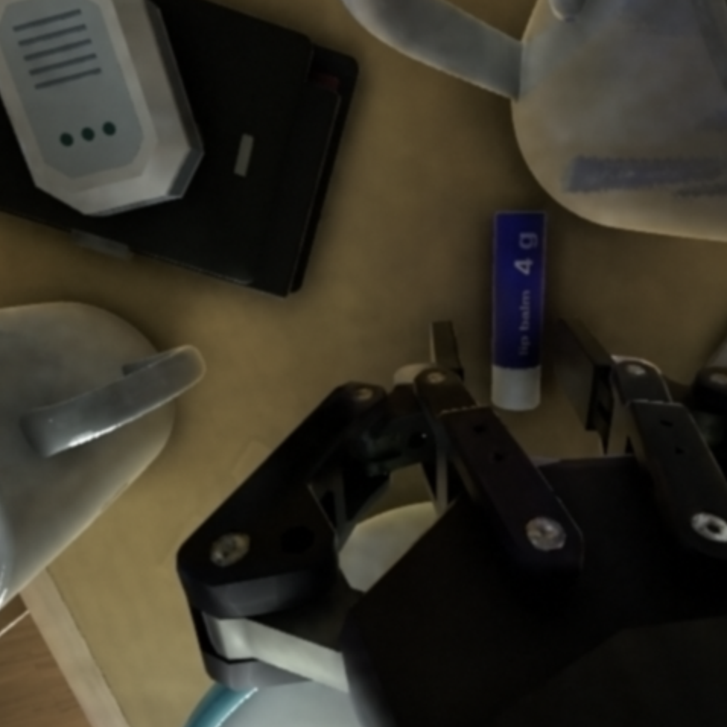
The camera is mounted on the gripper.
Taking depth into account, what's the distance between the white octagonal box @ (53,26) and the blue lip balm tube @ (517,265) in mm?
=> about 141 millimeters
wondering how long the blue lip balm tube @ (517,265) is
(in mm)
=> about 47 millimeters
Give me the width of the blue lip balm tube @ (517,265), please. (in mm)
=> about 17 millimeters
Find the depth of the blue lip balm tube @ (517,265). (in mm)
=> about 161 millimeters
